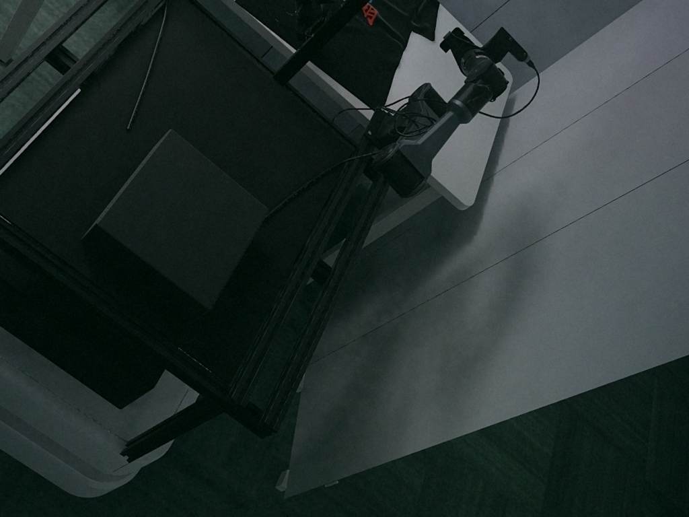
Q1. The wire at <160, 33> — depth? Report lengths in m. Leave out the unit.
A1. 1.65

Q2. What's the distance to the point at <32, 304> from the camera position? Report lengths in m. Leave out the unit.
A2. 1.56

Q3. What is the distance between the camera and the point at <562, 165>? Report lengths in m. Leave out the unit.
A3. 1.99

Q4. What is the distance between the camera and the point at <185, 133>? Report lengths in m. Leave out the unit.
A4. 1.60

Q5. Which is farther from the spot the photo was taken from, the point at <324, 85> or the point at <39, 187>?
A5. point at <324, 85>

Q6. Is it the case that the point at <553, 485> lies farther from the camera than the point at <187, 445>?
A6. Yes

Q7. Estimate, in the real 3D scene, the distance from the point at <562, 165> to the wire at <160, 33>. Report lengths in m. Leave out the unit.
A7. 0.96

